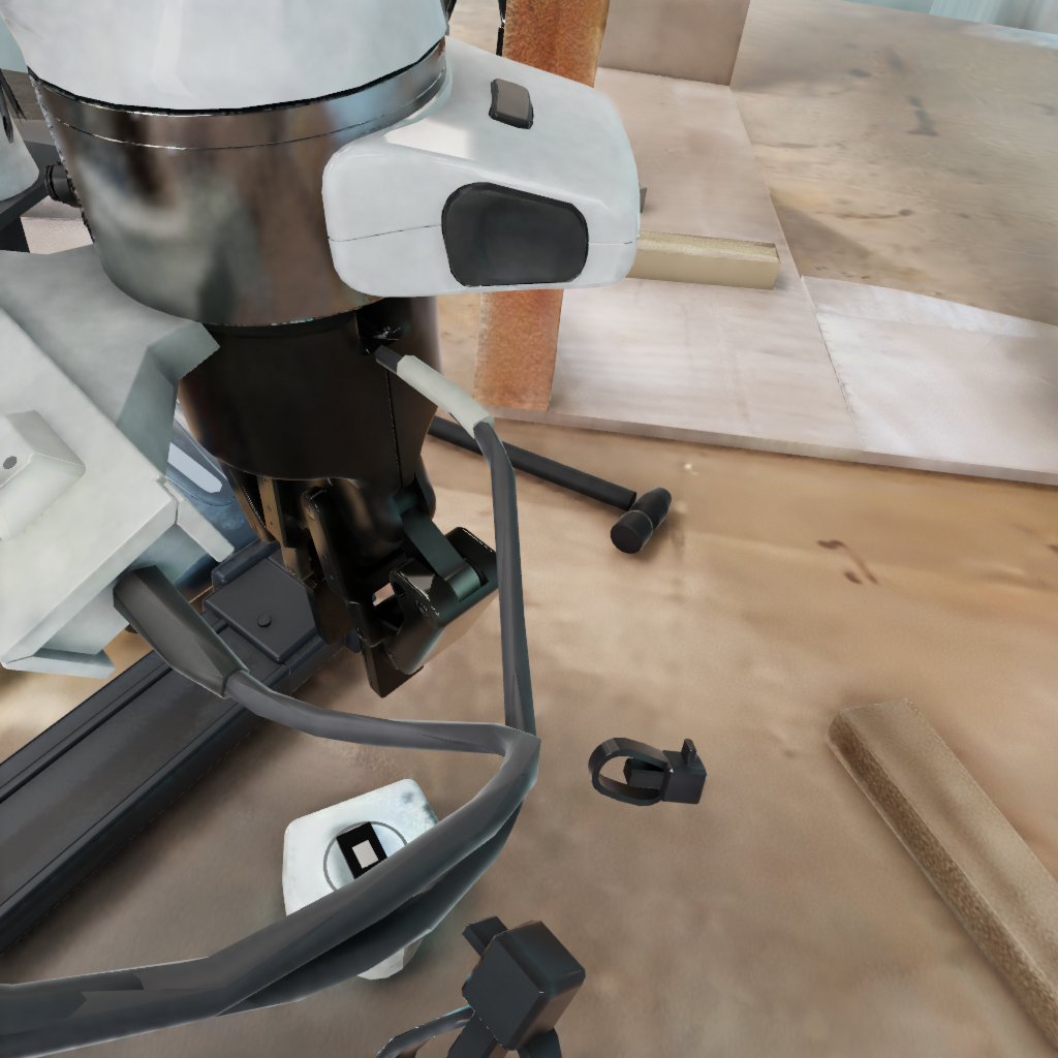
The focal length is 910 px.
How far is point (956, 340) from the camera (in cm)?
78.7
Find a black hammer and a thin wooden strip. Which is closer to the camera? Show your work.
Black hammer: at (646, 516), depth ≈ 55.4 cm
Thin wooden strip: at (935, 809), depth ≈ 41.8 cm
Compare the depths: 41.8 < 55.4
Closer to the camera: thin wooden strip
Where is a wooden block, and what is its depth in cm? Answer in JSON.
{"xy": [701, 269], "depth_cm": 80.2}
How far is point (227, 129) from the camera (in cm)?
16.7
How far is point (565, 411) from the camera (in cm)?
64.2
